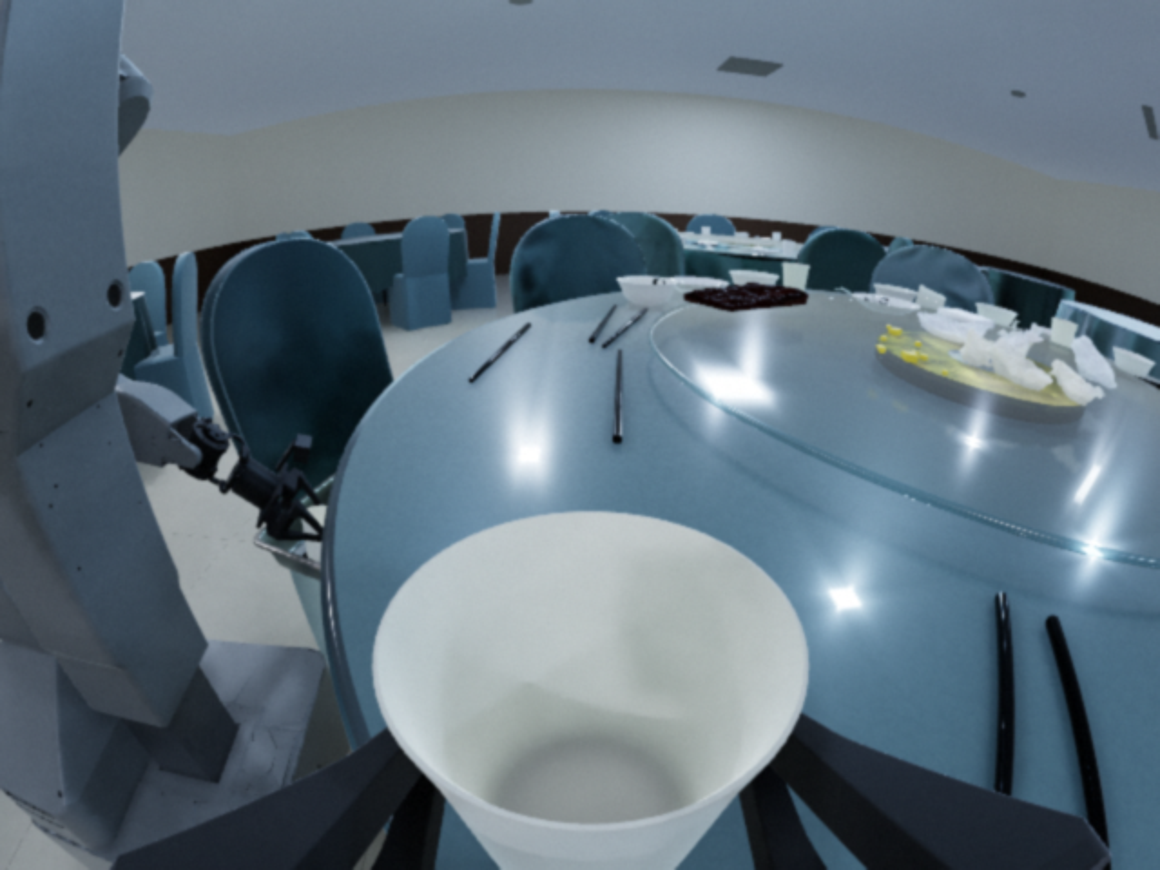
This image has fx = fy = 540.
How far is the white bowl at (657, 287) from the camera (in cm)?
100.4
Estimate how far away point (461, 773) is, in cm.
9.4
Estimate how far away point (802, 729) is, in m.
0.070
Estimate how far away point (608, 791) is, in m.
0.112
